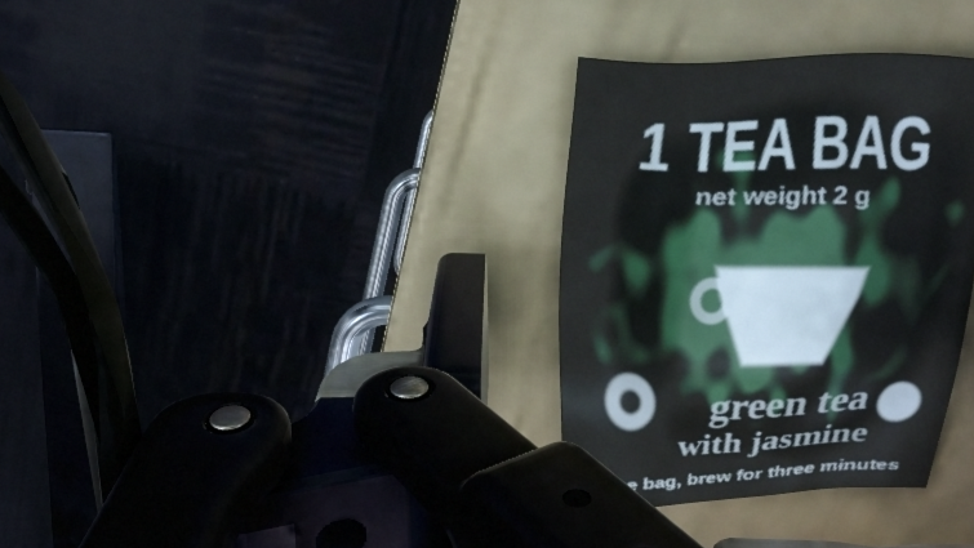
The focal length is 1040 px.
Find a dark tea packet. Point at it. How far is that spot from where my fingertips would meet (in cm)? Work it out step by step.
Where the fingertips would meet: at (731, 287), depth ≈ 16.9 cm
Dark tea packet: at (724, 308), depth ≈ 16.1 cm
Ahead = object depth - fingertip depth = 16.1 - 16.9 = -0.8 cm
Right of the fingertips ≈ -0.3 cm
Down from the fingertips ≈ 0.3 cm
Total distance = sqrt(ahead^2 + right^2 + down^2) = sqrt((-0.8)^2 + (-0.3)^2 + 0.3^2) = 0.9 cm
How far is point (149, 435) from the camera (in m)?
0.105
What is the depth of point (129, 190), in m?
1.071
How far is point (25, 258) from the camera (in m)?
1.092
